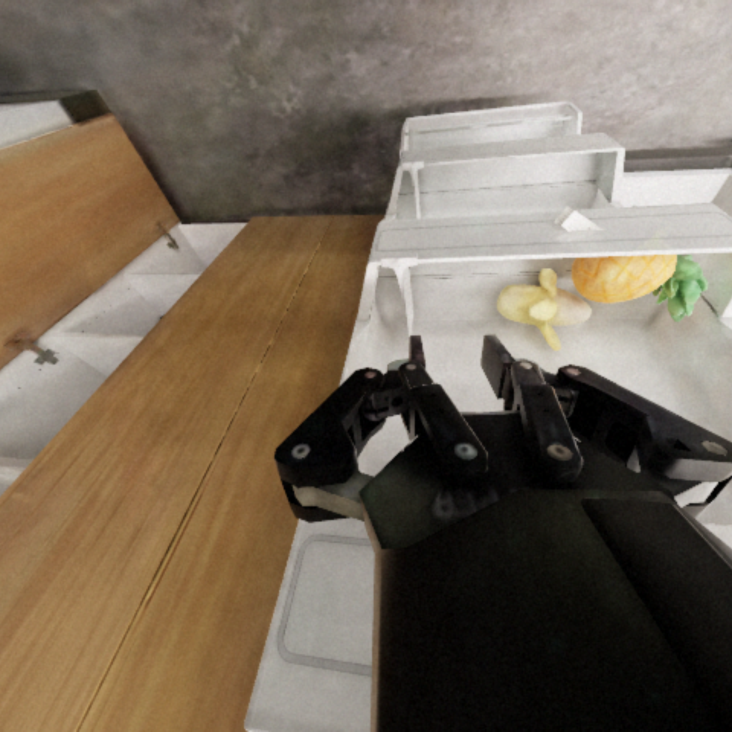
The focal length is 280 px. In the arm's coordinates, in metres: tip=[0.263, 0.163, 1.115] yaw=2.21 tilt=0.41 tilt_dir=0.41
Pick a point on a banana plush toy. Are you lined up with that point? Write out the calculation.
Banana plush toy: at (561, 307)
Going straight down, the gripper lands at: (444, 74)
Gap right in the picture ≈ 0.168 m
Gap up in the picture ≈ -0.125 m
Picture right, in the arm's axes = (cos(yaw), sin(yaw)) = (cos(2.21), sin(2.21)) = (-0.597, 0.803)
Picture up, in the arm's axes = (-sin(yaw), cos(yaw)) = (-0.803, -0.597)
Move = gap right × picture right + gap up × picture up = 0.168 × (-0.597, 0.803) + (-0.125) × (-0.803, -0.597) = (0.000, 0.210) m
Goal = tip + move = (0.263, 0.163) + (0.000, 0.210) = (0.263, 0.373) m
Length of the move = √(0.000² + 0.210²) = 0.210 m
Lined up (within 0.02 m)? 0.210 ≥ 0.02, so no
